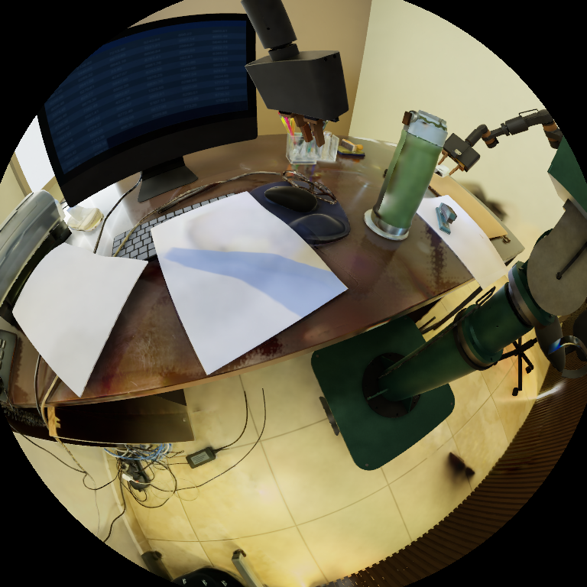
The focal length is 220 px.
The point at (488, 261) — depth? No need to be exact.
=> approx. 0.38 meters
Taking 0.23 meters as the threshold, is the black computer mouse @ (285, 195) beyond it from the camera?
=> yes
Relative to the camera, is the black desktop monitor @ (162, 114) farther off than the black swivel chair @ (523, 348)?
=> no
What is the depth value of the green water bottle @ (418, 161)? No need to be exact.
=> approx. 0.25 meters
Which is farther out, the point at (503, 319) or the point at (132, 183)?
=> the point at (132, 183)
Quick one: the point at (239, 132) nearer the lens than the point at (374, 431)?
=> yes
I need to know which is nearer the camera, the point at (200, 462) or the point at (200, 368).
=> the point at (200, 368)
